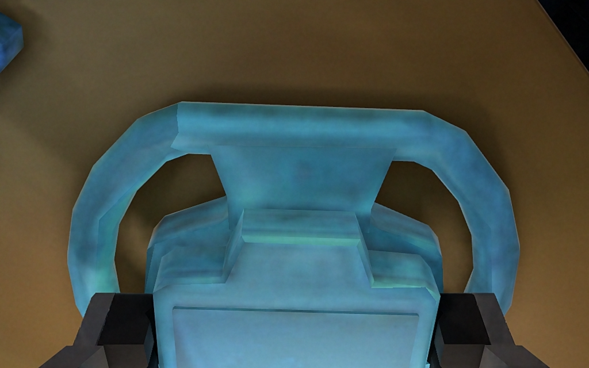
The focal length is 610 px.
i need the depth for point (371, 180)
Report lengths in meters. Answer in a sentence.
Relative to the camera, point (371, 180) sits at a depth of 0.128m.
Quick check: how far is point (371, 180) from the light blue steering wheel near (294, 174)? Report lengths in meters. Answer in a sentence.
Point (371, 180) and the light blue steering wheel near (294, 174) are 0.016m apart.
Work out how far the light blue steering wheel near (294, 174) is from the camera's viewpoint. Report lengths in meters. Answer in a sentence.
The distance from the camera to the light blue steering wheel near (294, 174) is 0.127m.
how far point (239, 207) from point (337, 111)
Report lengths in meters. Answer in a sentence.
A straight line from point (239, 207) to point (337, 111) would be 0.029m long.
